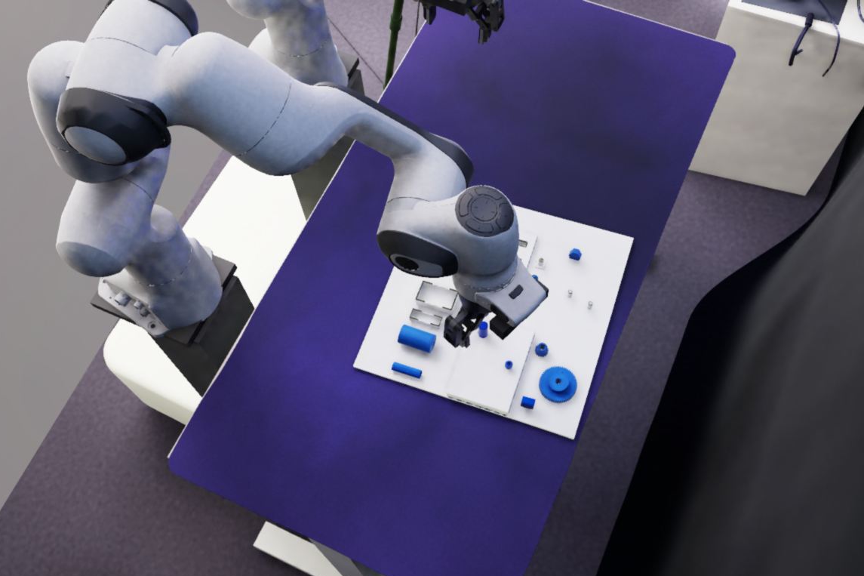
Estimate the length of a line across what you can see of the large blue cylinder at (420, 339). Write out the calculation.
Real span ≈ 6.3 cm
Opposite edges: (399, 332), (434, 344)
Span in pixels = √((434 - 399)² + (344 - 332)²) = 37 px
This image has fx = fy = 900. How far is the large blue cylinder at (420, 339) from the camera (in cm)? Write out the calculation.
Depth = focal length × real span / span in pixels = 900 × 6.3 / 37 = 153.2 cm
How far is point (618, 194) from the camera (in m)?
1.636
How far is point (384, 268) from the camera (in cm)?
160.6
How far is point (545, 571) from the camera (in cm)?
217.9
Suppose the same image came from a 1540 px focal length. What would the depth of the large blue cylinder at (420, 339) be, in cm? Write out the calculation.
Depth = focal length × real span / span in pixels = 1540 × 6.3 / 37 = 262.2 cm
